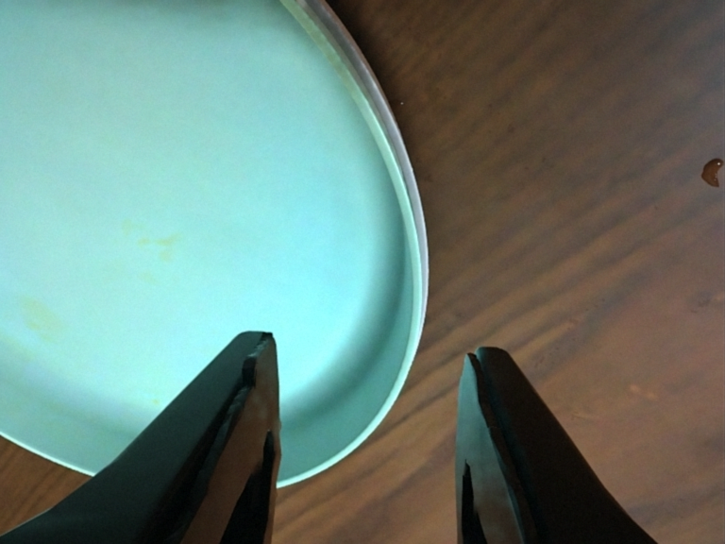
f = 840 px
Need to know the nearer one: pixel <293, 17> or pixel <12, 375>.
Pixel <293, 17>.
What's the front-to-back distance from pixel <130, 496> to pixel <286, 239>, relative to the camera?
15.1cm.
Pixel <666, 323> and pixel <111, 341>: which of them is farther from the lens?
Pixel <111, 341>.
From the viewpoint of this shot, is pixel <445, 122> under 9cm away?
No.
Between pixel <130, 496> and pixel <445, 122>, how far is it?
14.8cm.
